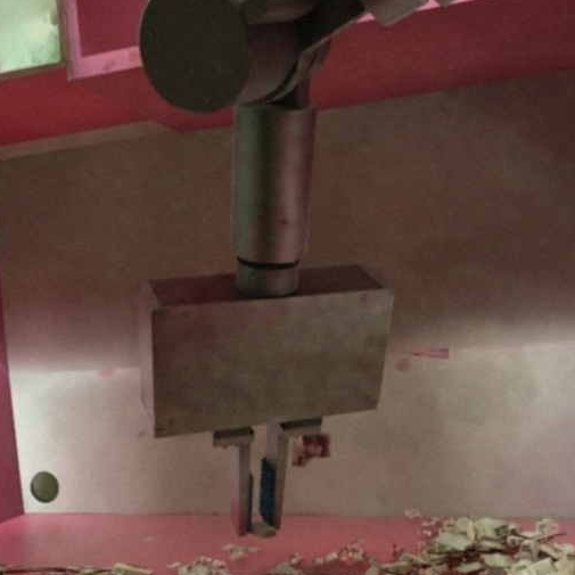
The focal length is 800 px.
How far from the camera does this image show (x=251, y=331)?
1.478 feet

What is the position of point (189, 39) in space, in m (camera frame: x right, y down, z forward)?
(-0.040, -0.100, 0.340)

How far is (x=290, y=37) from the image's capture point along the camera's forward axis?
365mm

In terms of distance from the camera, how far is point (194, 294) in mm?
447

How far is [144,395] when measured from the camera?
1.572 ft

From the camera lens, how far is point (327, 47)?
0.413 m

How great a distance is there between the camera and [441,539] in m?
0.537

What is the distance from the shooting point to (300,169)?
42.6cm

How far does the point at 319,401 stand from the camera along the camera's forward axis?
485 mm

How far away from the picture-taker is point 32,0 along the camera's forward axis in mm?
567

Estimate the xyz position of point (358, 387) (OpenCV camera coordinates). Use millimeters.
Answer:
(43, 63, 491)

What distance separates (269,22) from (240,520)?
31.3cm

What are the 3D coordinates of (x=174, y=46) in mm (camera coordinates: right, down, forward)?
(-47, -98, 344)
